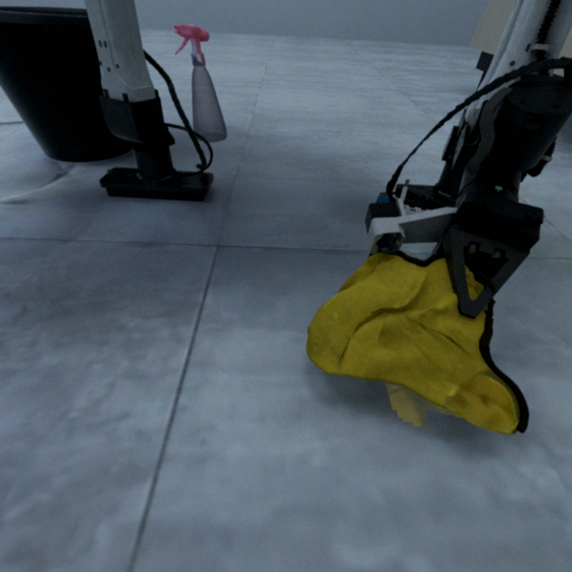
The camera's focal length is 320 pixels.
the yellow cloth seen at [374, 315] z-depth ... 296 mm
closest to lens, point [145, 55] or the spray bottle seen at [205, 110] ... point [145, 55]
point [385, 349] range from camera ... 273 mm
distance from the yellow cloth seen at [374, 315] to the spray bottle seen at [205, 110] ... 738 mm
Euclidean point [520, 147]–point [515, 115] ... 31 mm
